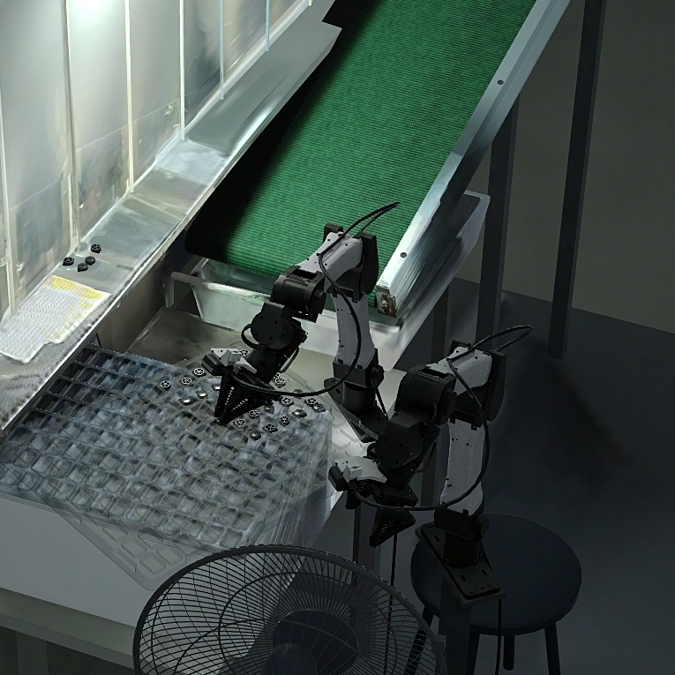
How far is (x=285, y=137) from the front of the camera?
459.5cm

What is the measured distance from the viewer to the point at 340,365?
4.17 meters

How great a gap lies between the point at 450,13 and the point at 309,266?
116.2 centimetres

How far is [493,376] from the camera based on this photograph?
143.93 inches

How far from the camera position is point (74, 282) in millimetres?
3942

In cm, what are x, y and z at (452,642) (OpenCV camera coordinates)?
(20.7, 55.2, 403.2)

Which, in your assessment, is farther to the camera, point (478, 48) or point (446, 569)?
point (478, 48)

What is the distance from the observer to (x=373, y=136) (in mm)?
4574

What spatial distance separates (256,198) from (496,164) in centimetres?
58.9

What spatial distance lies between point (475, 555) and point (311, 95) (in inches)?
47.24

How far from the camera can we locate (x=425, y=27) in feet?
15.61

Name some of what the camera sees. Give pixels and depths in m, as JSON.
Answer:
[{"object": "white paper sheet", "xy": [45, 326], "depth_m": 3.831}]

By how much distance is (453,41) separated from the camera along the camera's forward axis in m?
4.72

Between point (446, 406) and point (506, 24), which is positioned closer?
point (446, 406)

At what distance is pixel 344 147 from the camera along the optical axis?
14.963 ft

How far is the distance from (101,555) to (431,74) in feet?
4.76

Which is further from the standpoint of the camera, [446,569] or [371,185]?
[371,185]

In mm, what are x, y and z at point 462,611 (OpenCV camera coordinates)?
(224, 490, 3994)
